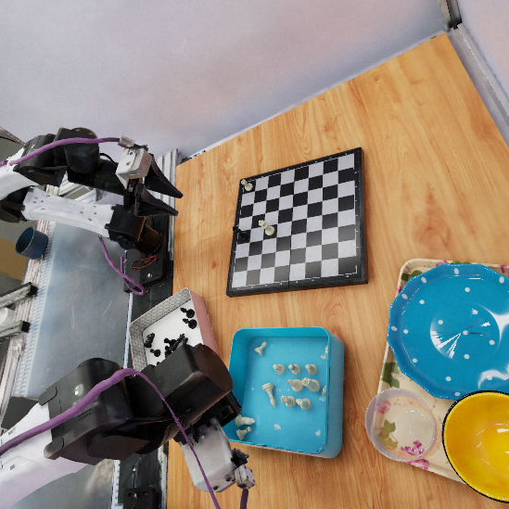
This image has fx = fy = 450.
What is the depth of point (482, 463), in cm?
54.0
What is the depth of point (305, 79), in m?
1.09
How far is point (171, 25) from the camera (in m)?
0.96
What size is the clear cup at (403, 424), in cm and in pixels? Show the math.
Actual size ≈ 8.3 cm
Edges: (373, 445), (429, 408)
Size in pixels = √((429 - 373)² + (445 - 408)²) = 67 px
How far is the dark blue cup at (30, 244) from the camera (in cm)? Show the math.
Actual size ≈ 8.8 cm
Edges: (25, 256), (38, 230)
Size in pixels = √((38 - 25)² + (256 - 230)²) = 29 px
Depth = focal length × actual size / size in pixels = 450 × 8.8 / 29 = 136.6 cm
